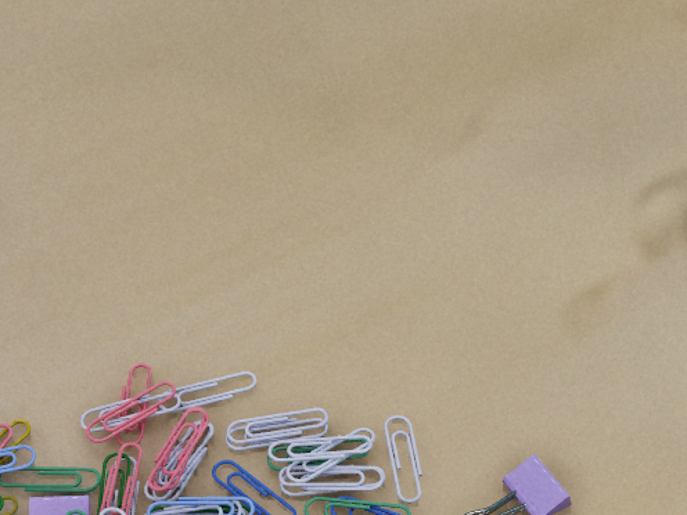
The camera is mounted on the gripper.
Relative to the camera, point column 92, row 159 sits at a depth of 53.1 cm.
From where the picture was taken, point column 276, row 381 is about 47.3 cm away.
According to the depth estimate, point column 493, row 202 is 51.5 cm from the camera.
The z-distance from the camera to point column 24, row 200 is 52.0 cm.
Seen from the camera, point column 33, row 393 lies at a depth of 47.2 cm.
